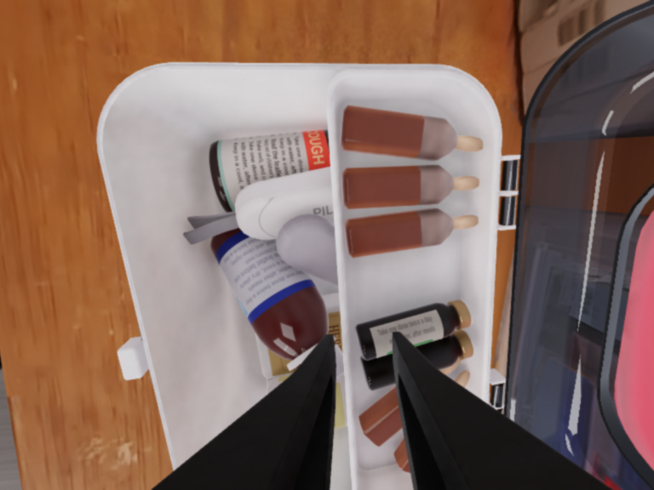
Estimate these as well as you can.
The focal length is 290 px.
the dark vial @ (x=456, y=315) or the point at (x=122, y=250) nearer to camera the point at (x=122, y=250)
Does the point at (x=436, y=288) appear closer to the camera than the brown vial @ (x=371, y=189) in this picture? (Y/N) N
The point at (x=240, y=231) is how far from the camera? 6.9 in
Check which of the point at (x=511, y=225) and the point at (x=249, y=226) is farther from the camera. the point at (x=249, y=226)
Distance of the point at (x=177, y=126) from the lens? 5.6 in
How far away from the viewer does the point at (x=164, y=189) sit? 5.6 in
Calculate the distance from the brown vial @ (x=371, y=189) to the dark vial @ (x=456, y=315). 2.9 in
